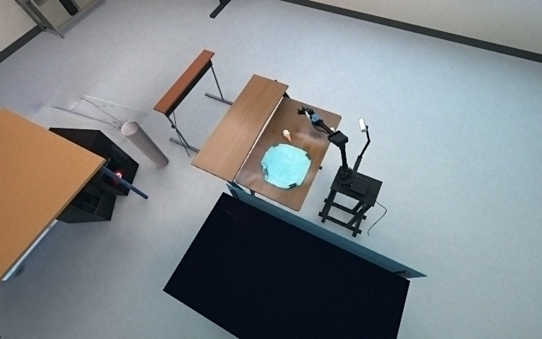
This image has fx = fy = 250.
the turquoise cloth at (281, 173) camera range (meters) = 1.61
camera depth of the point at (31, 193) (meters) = 1.66
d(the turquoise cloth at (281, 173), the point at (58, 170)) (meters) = 1.57
